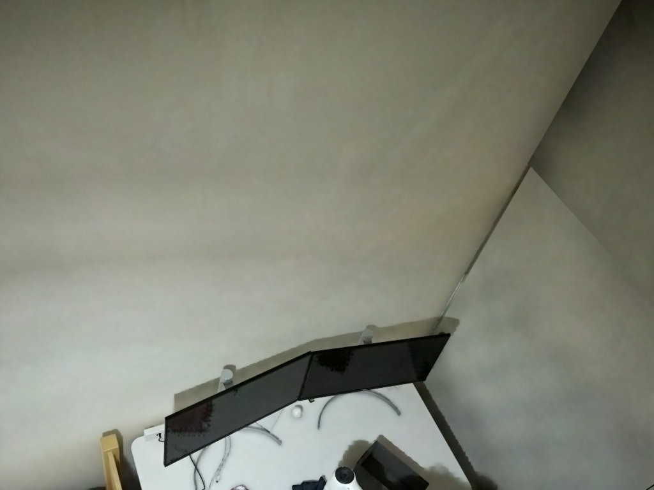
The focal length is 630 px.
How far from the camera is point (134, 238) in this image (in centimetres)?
177.2

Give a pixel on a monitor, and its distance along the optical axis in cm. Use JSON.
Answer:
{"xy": [379, 358], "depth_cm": 263.7}

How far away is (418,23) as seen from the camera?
162.9 cm

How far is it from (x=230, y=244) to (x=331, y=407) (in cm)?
127.0

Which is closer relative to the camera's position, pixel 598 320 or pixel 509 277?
pixel 598 320

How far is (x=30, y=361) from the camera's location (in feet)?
6.521

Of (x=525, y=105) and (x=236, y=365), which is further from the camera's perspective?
(x=236, y=365)

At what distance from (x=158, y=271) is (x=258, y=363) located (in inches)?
34.38

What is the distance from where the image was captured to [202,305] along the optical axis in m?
2.164

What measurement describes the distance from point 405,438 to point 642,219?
148.8cm

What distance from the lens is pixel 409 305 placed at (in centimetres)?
286.8

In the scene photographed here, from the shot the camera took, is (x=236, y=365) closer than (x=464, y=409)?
Yes

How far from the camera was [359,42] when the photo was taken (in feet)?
5.221

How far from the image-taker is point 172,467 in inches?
102.55

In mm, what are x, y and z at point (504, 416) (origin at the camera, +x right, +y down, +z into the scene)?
(798, 772, 2823)

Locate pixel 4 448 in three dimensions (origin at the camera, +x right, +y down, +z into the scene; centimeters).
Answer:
(-118.2, 74.7, 230.3)

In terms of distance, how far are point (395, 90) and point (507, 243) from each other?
41.96 inches

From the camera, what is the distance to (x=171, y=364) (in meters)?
2.364
